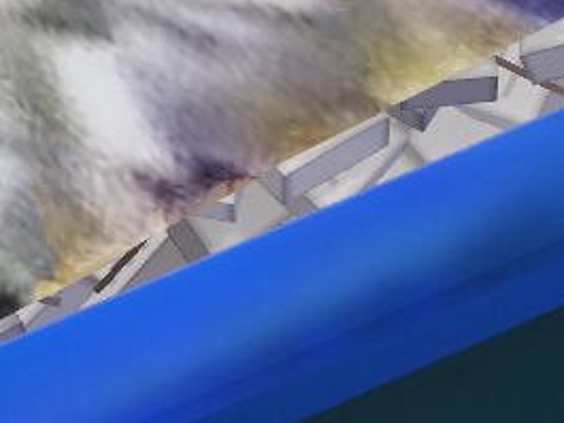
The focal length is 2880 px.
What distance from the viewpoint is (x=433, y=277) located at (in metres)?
0.272

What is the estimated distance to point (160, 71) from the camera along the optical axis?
1.014 feet

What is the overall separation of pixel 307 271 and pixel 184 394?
0.017 m

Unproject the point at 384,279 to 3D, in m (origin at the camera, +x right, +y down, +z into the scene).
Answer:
(0.010, 0.006, 0.272)

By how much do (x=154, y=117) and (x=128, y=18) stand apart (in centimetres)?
1.2

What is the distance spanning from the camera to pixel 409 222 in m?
0.275

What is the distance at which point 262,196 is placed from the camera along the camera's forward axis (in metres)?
0.317

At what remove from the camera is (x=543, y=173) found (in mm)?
277

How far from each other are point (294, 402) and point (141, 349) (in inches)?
0.63

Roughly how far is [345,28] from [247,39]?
0.011m

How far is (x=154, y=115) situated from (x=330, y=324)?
0.046 m

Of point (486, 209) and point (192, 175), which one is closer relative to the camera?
point (486, 209)

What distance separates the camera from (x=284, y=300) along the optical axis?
0.891 feet

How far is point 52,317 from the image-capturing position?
0.315 m

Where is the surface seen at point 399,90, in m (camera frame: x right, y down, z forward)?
(0.012, -0.013, 0.307)

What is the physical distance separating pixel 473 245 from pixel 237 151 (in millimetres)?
40

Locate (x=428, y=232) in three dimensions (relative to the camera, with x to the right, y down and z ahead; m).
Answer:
(0.014, 0.002, 0.275)

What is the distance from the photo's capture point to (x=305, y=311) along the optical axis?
271 millimetres

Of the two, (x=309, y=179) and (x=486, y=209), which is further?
(x=309, y=179)

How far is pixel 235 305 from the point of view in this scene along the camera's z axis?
272mm
